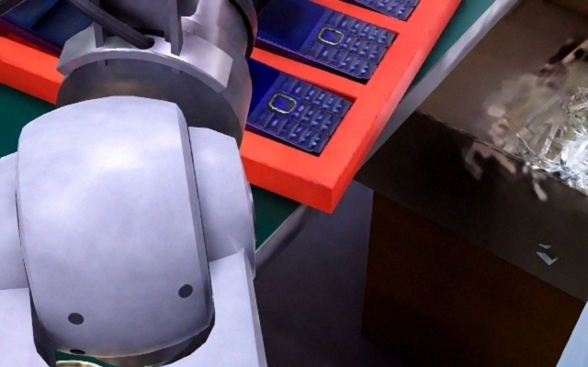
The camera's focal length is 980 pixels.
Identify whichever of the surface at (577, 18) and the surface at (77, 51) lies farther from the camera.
The surface at (577, 18) is further away.

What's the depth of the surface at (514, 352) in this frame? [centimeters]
116.9cm, roughly.

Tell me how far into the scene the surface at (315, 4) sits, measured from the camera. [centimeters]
I'd say 70.3cm.

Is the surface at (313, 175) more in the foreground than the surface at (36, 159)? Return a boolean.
False

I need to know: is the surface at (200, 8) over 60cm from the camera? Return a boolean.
False

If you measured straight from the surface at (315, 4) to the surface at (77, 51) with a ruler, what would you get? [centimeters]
That's roughly 36.2cm.

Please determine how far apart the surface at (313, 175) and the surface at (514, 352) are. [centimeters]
~64.8cm

